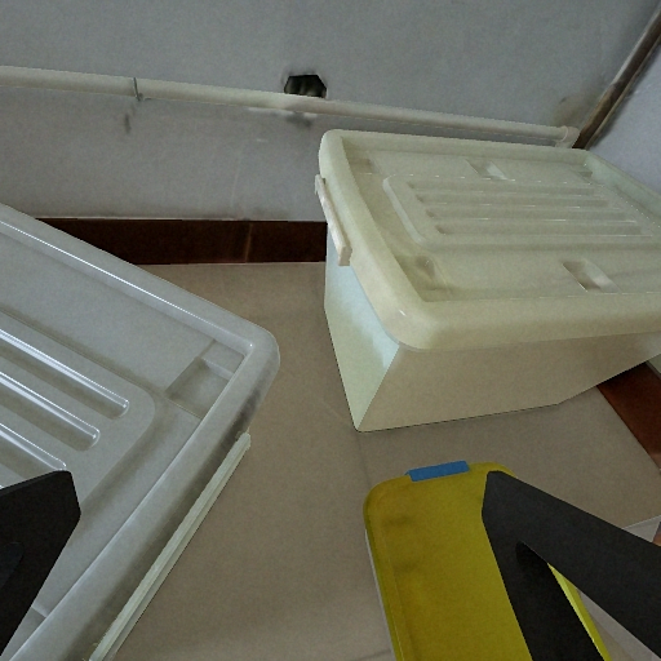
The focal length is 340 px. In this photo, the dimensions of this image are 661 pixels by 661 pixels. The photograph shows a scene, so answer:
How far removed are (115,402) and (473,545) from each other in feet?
1.371

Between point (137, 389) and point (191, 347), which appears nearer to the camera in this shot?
point (137, 389)

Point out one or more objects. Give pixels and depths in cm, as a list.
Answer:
- cream storage box (399, 373): 42.7 cm
- dark brown rod (626, 67): 67.6 cm
- white pipe (234, 94): 56.7 cm
- yellow-lidded box (446, 470): 44.1 cm
- white storage box (110, 635): 20.7 cm

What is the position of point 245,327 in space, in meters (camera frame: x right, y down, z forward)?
(-0.091, -0.003, 0.363)

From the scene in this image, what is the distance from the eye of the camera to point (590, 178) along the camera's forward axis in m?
0.663

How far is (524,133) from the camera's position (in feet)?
2.387

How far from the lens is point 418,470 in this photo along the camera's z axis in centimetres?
43.6

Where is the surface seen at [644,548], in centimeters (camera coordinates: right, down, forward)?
(4.3, 3.0, 4.6)

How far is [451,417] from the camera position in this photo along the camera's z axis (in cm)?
65.9

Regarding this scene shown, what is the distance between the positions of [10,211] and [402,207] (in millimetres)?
496

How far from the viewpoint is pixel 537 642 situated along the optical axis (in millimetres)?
62

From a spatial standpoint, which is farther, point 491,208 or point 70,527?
point 491,208

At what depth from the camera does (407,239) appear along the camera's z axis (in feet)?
1.370

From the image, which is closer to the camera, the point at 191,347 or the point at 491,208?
the point at 191,347

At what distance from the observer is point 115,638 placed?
20.7 centimetres

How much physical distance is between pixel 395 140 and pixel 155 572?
0.638 metres

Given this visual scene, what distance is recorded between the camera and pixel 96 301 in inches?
14.65

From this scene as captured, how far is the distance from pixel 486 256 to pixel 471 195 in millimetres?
137
